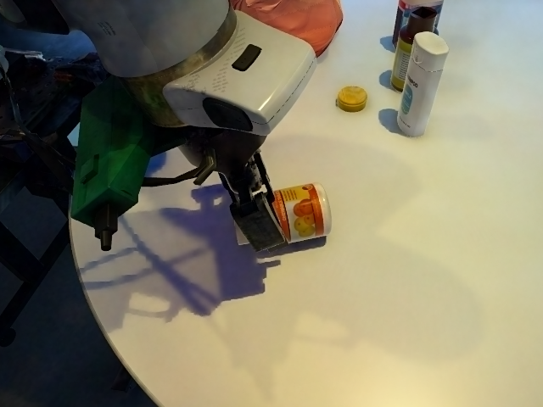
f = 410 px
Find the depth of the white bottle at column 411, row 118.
20.1 inches.
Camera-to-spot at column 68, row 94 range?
30.6 inches.
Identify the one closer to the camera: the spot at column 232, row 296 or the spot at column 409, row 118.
The spot at column 232, row 296.
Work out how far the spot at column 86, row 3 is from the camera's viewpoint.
8.0 inches.
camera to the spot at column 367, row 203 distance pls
18.5 inches.
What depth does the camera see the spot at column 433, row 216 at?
17.8 inches.
